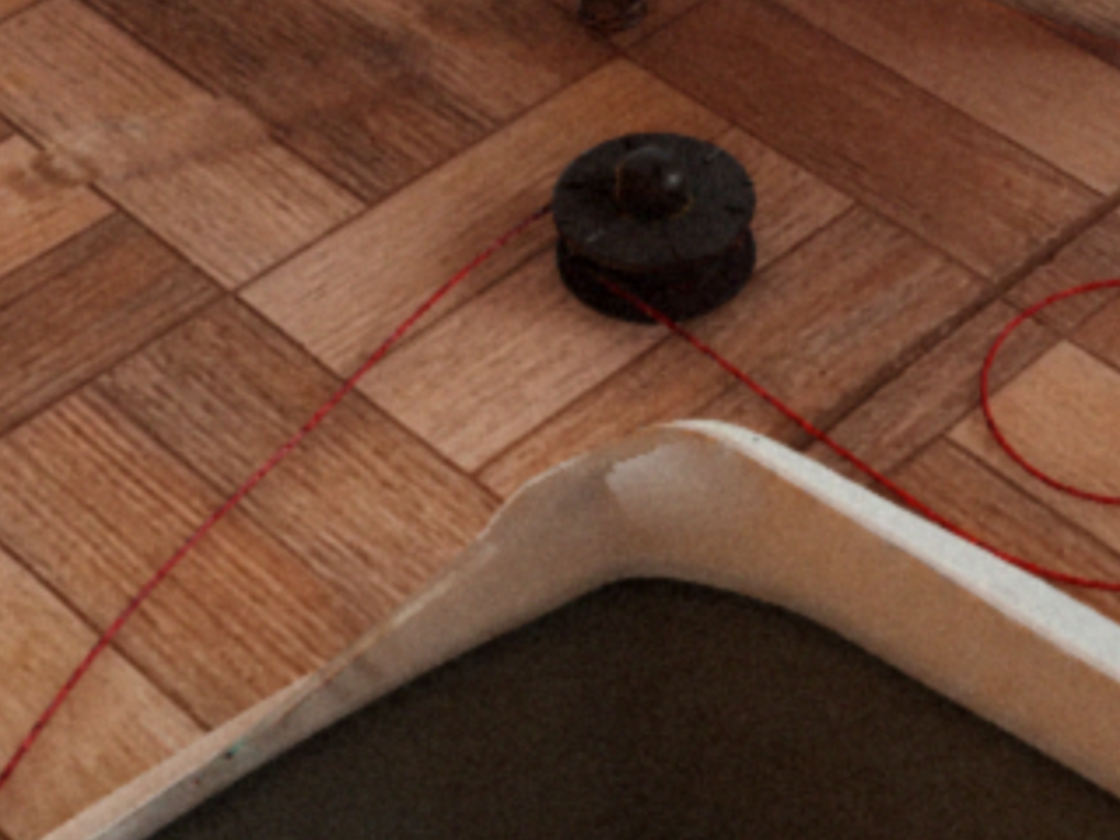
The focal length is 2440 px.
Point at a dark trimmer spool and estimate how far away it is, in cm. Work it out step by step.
Location: (635, 232)
Edge pixels: (556, 229), (751, 229)
Apparent span = 751 − 556 = 195 px
Physical span ≈ 5.3 cm
Distance = focal length × physical span ÷ apparent span = 2440 × 5.3 ÷ 195 = 66.3 cm
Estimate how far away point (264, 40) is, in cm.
75.4
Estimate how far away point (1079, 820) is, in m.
0.45
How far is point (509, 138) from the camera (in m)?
0.72
